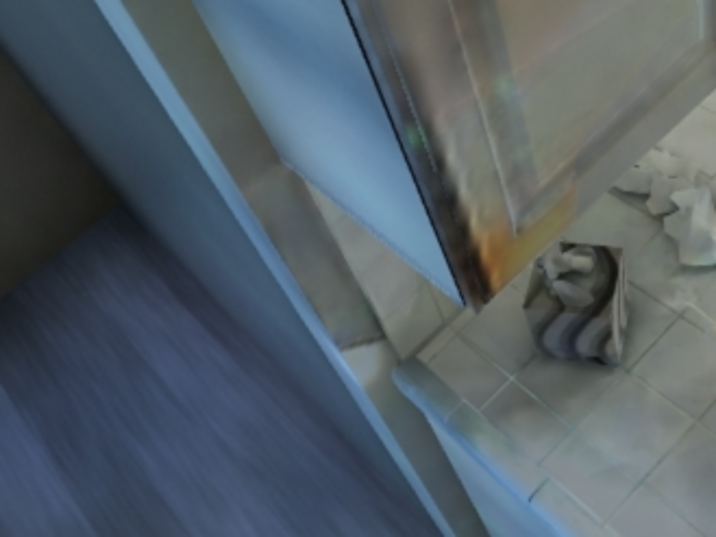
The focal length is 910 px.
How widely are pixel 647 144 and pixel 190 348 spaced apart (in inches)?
79.56

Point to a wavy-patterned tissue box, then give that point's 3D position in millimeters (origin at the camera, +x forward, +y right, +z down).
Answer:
[599, 346], at (1219, 324, 104)

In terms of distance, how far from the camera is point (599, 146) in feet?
2.564

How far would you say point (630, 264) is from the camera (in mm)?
1333

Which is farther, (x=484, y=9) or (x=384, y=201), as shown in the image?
(x=384, y=201)

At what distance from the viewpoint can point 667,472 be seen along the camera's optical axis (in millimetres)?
1152

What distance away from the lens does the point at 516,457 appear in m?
1.222

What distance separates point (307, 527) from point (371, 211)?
5.173 feet

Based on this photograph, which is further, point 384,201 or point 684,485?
point 684,485

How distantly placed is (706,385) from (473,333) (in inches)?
13.01

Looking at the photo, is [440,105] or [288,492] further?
[288,492]

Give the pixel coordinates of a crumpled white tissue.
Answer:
(699,211)

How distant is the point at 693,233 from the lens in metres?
1.286

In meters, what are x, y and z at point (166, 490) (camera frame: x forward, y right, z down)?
(2.432, -0.489, 0.566)

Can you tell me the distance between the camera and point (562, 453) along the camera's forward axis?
1207mm

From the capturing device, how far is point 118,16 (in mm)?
832

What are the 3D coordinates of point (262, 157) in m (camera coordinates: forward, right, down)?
(0.969, -0.101, -0.118)

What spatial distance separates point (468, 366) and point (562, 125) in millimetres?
655

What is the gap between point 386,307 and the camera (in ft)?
4.118
